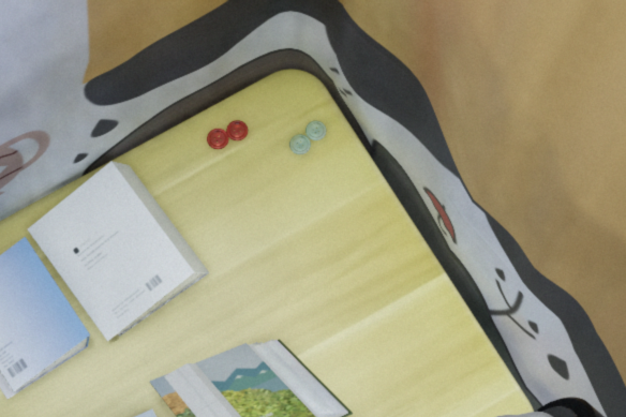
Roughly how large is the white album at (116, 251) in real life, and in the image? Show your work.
True size: about 18.7 cm
Edges: (73, 192), (159, 308)
Apparent size = sqrt((159 - 73)^2 + (308 - 192)^2) = 144 px
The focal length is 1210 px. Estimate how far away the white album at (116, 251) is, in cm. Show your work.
Distance = focal length * true size / apparent size = 1210 * 18.7 / 144 = 157.1 cm
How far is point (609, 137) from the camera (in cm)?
89.6
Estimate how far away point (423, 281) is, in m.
1.562
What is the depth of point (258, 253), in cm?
157.3
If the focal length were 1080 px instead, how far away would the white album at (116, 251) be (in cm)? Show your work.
Distance = focal length * true size / apparent size = 1080 * 18.7 / 144 = 140.2 cm
